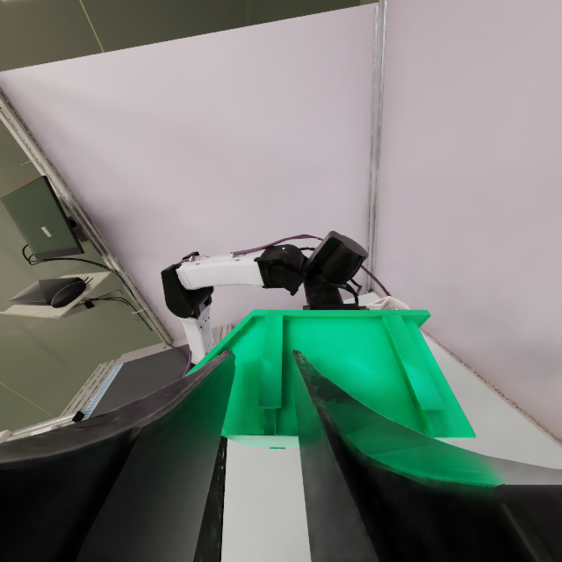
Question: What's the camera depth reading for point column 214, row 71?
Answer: 546 millimetres.

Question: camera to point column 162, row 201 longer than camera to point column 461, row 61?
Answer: Yes.

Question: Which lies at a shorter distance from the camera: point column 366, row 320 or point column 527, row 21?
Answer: Point column 366, row 320.

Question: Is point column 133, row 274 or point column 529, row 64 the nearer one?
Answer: Point column 529, row 64.

